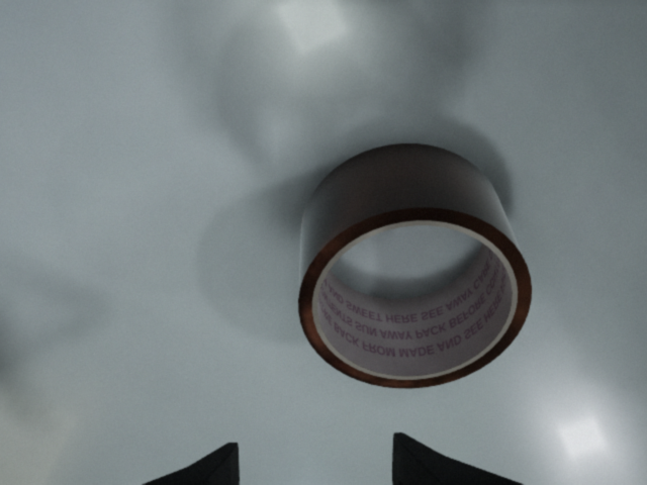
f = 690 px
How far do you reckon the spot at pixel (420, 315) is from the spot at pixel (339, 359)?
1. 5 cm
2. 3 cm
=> 1.
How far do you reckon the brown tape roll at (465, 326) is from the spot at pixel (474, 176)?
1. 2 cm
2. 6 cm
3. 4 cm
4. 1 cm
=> 2.
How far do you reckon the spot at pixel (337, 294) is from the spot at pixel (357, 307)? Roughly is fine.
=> 1 cm
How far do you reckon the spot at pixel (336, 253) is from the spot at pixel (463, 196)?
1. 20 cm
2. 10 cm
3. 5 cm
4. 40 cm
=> 3.
